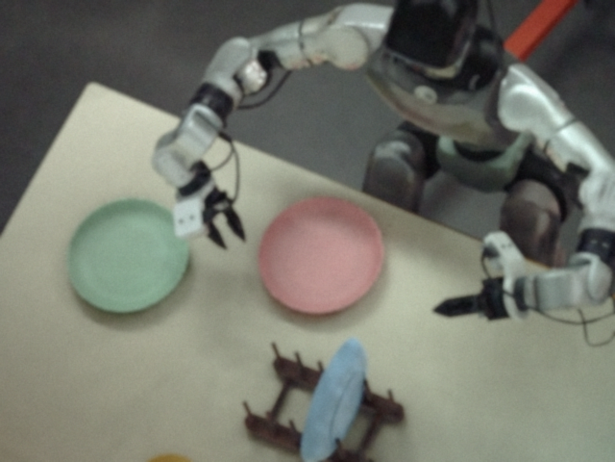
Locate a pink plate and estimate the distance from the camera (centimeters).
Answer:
(320,274), 354.2 centimeters

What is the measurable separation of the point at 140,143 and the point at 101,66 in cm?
99.3

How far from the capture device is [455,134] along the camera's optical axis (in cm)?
339.1

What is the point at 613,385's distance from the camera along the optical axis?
11.191ft

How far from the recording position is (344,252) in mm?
3552

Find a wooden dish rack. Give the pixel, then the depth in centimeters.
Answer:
(254,421), 343.4 centimeters

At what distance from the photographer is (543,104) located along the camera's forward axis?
326.6 cm

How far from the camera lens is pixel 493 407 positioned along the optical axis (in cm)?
342.2

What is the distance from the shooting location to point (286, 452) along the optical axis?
135.28 inches

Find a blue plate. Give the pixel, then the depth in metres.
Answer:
(324, 408), 3.259 metres

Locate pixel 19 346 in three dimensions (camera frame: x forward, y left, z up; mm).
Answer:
(3568, 444, -177)

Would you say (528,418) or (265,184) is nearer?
(528,418)

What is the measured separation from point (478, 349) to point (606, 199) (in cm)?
38.3

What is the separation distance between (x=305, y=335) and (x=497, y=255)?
0.454 m

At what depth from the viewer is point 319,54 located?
3.394 m

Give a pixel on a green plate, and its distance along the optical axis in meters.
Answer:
[130, 255], 3.600 meters

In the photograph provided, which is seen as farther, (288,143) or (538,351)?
(288,143)

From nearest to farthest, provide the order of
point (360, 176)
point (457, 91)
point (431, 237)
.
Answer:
1. point (457, 91)
2. point (431, 237)
3. point (360, 176)

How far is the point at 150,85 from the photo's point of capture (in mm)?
4617

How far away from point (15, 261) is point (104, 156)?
22.1 centimetres

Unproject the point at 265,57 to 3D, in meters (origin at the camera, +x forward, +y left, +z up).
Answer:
(3.444, 0.062, 0.259)
